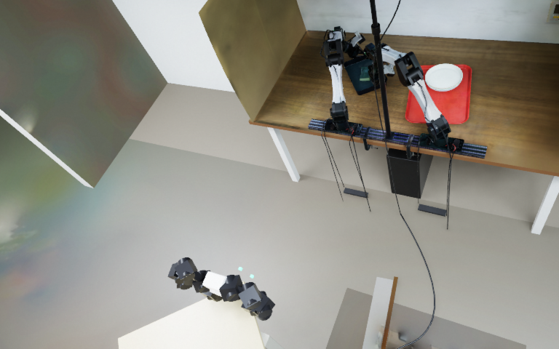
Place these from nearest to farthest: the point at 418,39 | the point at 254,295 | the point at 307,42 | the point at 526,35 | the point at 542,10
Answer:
1. the point at 254,295
2. the point at 542,10
3. the point at 526,35
4. the point at 418,39
5. the point at 307,42

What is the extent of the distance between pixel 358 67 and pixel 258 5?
67.4 cm

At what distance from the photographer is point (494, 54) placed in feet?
7.509

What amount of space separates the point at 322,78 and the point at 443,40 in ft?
2.351

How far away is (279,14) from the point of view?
255.4cm

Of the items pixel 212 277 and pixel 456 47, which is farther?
pixel 456 47

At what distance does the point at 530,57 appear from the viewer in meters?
2.210

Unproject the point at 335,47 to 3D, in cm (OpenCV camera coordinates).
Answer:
(28.9, -65.0, 219.2)

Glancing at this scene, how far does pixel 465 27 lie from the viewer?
2.355 meters

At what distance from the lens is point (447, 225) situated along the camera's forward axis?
2.549m

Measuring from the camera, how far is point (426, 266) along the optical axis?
249.3 centimetres

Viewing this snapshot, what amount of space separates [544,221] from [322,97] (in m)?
1.375

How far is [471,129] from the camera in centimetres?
207.1

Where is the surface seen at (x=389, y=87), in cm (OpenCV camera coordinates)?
(60.7, -48.2, 237.2)

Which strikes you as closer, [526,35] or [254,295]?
[254,295]

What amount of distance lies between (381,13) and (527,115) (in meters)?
1.003

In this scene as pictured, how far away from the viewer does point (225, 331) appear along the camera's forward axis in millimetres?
1869
